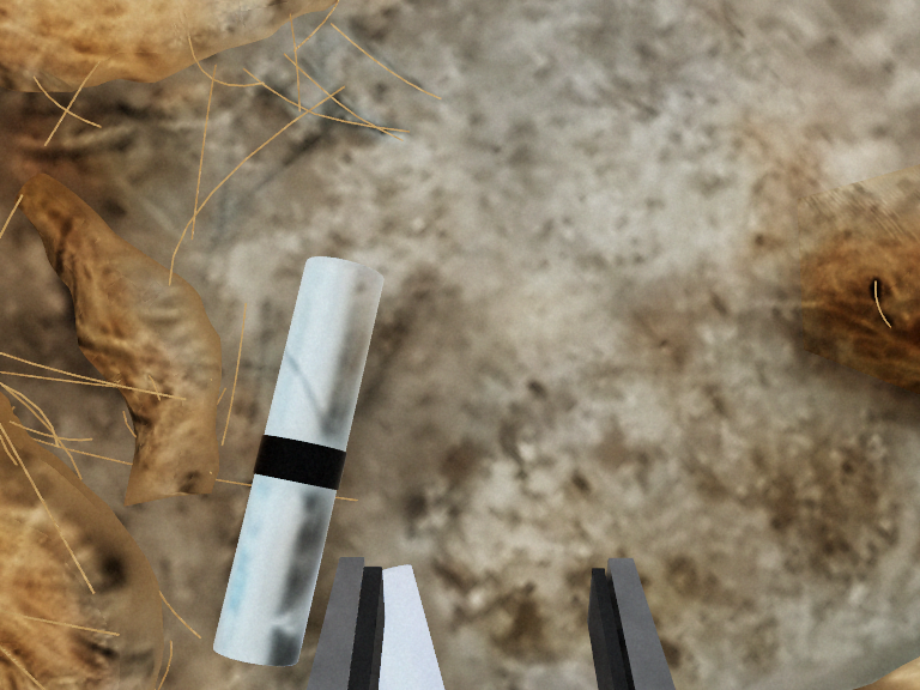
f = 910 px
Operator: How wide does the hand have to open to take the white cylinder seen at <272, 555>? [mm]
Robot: 19 mm
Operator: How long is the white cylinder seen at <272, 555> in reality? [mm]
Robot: 89 mm
